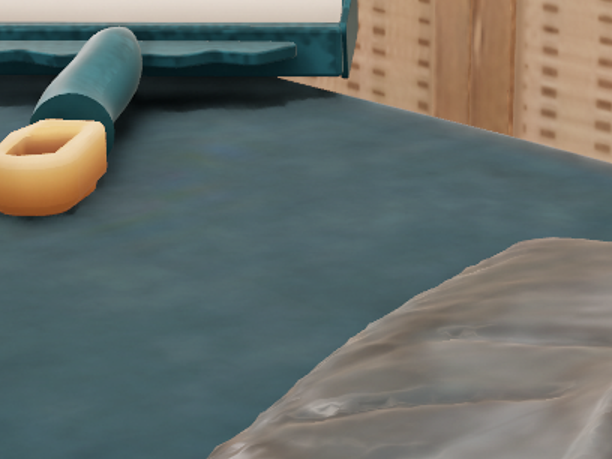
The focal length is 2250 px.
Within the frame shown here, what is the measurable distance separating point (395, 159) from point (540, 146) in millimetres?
54

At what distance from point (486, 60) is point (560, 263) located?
64.7cm

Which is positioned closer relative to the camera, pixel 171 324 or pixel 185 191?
pixel 171 324

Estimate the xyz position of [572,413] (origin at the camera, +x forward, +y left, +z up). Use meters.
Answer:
(0.441, -0.052, -0.036)

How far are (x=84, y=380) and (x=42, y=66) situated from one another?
1.013 feet

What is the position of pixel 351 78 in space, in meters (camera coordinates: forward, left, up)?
(1.291, -0.026, 0.086)

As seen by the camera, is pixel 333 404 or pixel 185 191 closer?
pixel 333 404

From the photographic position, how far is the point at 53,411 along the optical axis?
57.6 centimetres

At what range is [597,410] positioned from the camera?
0.44 m

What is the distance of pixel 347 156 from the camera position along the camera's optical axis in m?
0.80

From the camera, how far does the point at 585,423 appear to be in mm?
434

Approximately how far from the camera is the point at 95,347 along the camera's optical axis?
2.034ft

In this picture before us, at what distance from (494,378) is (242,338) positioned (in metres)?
0.17

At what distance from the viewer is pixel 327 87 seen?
1.31 metres

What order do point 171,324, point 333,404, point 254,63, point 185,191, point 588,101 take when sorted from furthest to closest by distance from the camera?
point 588,101
point 254,63
point 185,191
point 171,324
point 333,404

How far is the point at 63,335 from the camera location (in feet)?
2.06

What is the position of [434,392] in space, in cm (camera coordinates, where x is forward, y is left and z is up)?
(46.4, -2.6, -3.4)

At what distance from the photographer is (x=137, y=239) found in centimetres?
71.1

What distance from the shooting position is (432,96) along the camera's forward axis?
48.64 inches

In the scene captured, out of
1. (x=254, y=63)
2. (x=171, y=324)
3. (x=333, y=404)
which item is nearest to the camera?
(x=333, y=404)

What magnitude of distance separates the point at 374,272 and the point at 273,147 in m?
0.14

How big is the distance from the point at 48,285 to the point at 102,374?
76 mm

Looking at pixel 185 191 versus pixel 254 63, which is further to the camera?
pixel 254 63
